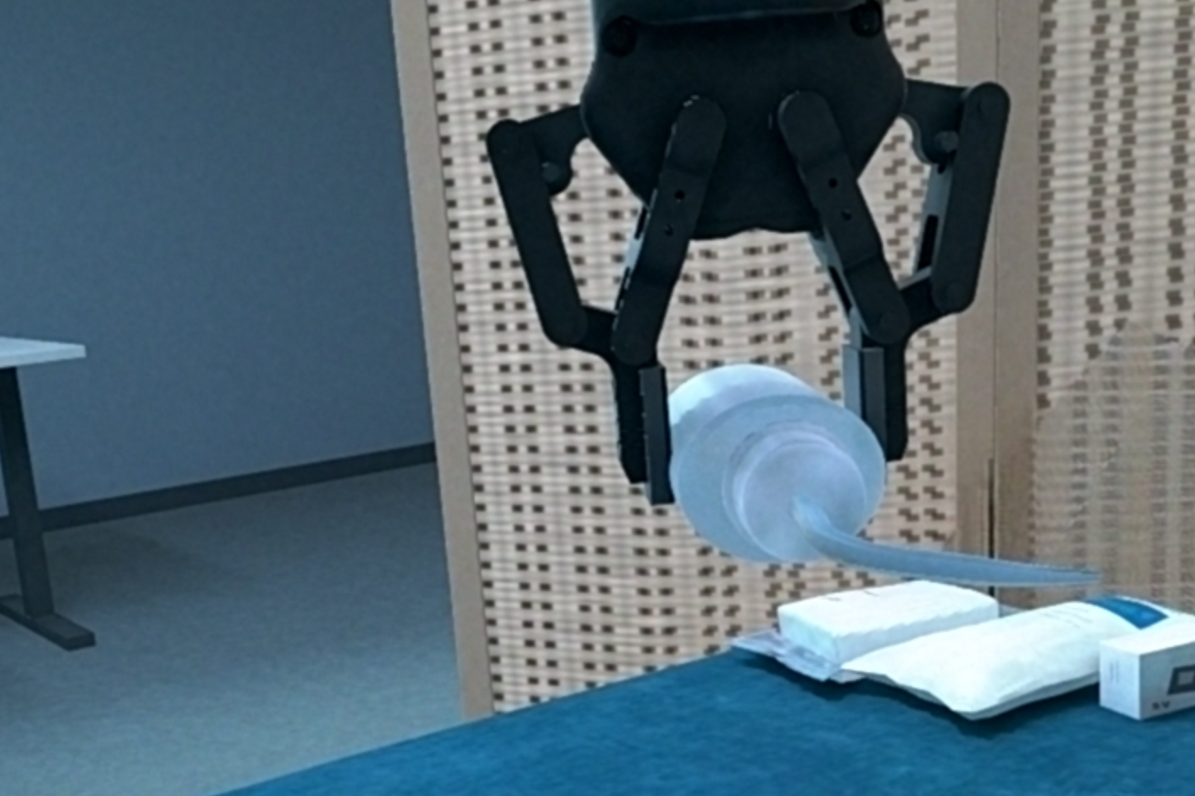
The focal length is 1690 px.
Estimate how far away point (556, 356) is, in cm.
154.3
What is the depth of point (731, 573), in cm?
152.4
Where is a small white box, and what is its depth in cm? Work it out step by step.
Location: (1141, 669)
Endpoints: (1155, 630), (1173, 711)
Apparent size = sqrt((1173 - 1155)^2 + (711 - 630)^2) = 83 px
True size: about 4.2 cm
Depth = focal length * true size / apparent size = 1690 * 4.2 / 83 = 85.5 cm
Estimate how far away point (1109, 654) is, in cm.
84.2
